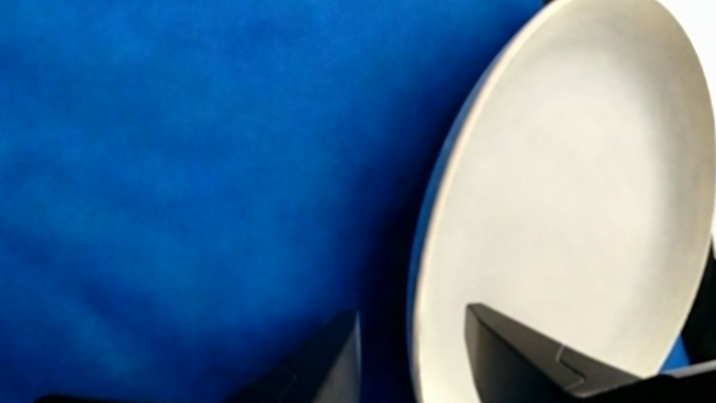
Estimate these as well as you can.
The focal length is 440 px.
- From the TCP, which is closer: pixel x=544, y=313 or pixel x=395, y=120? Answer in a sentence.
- Go with pixel x=395, y=120.
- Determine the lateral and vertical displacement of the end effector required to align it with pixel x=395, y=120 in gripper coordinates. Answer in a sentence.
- It's 0.003 m to the left and 0.050 m up.
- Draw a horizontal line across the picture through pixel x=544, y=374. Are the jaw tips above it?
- Yes.
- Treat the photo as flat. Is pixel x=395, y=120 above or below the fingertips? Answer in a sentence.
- In the photo, pixel x=395, y=120 is above the fingertips.
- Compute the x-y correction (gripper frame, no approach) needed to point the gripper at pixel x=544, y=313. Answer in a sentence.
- To center pixel x=544, y=313 on the tool axis, the gripper moves 0.059 m to the right and 0.026 m down.
